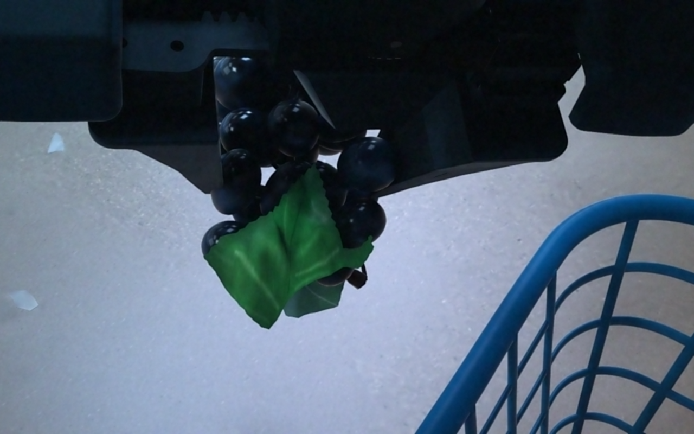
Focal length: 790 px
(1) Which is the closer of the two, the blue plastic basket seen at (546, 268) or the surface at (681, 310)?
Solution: blue plastic basket seen at (546, 268)
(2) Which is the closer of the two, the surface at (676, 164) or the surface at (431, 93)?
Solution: surface at (431, 93)
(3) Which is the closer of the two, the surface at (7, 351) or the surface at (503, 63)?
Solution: surface at (503, 63)
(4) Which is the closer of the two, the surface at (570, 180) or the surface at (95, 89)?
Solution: surface at (95, 89)
